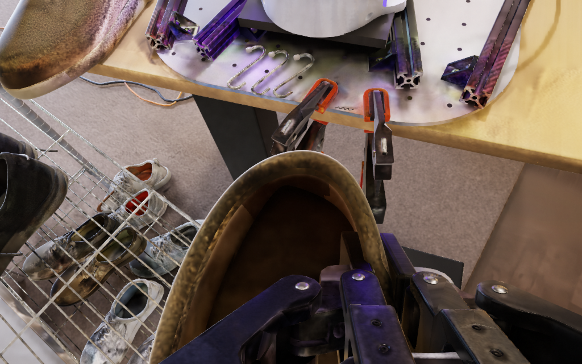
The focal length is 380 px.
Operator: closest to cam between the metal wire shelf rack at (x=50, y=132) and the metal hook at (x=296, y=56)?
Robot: the metal hook
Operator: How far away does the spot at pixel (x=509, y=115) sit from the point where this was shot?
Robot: 38.7 centimeters
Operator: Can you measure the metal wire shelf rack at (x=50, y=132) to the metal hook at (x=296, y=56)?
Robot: 88.4 centimeters
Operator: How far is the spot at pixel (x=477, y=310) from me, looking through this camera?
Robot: 9.9 centimeters
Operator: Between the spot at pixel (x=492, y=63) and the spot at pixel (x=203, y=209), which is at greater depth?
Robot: the spot at pixel (x=203, y=209)
